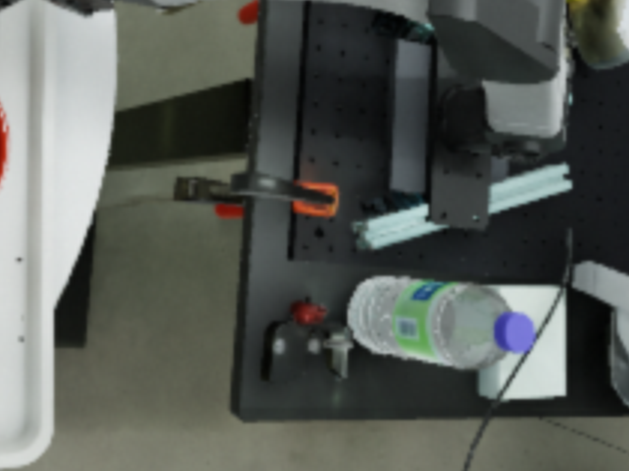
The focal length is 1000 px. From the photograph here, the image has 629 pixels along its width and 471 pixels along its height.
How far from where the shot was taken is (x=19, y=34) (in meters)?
0.853

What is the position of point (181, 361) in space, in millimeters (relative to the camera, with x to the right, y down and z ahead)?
(-229, 211, 1736)

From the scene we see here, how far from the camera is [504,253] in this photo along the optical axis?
3.330 ft

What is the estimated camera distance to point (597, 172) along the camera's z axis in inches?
42.66

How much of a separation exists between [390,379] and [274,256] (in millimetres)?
167

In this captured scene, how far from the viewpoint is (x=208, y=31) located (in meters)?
1.749

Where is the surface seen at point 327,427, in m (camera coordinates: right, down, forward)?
(0.021, 0.345, 1.896)

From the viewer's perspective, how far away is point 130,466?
1.691 m

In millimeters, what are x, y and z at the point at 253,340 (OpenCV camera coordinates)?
(-54, 89, 879)

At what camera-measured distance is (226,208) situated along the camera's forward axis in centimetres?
102.2

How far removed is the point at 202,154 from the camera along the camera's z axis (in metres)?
1.161

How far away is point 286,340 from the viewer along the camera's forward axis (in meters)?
0.875

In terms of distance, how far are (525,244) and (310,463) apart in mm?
962

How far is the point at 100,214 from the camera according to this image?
1651 millimetres
